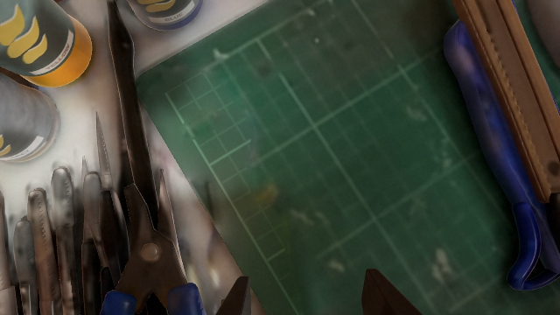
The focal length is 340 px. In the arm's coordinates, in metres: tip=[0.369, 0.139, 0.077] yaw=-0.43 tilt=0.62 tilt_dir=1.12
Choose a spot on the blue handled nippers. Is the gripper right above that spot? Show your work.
Blue handled nippers: pixel (157, 271)
Where the gripper would land: (297, 259)
Error right in the picture: about -0.057 m
Error up in the picture: about -0.002 m
Picture right, in the arm's axes = (cos(yaw), sin(yaw)) = (cos(-0.43), sin(-0.43)) = (0.909, -0.417)
Picture up, in the arm's axes = (-sin(yaw), cos(yaw)) = (0.417, 0.909)
Move = error right * picture right + error up * picture up = -0.057 * (0.909, -0.417) + (-0.002) * (0.417, 0.909) = (-0.053, 0.022) m
Target = tip + move = (0.369, 0.139) + (-0.053, 0.022) = (0.316, 0.161) m
Length of the move = sqrt((-0.053)^2 + 0.022^2) = 0.057 m
Lined up (within 0.02 m)? 0.057 >= 0.02, so no
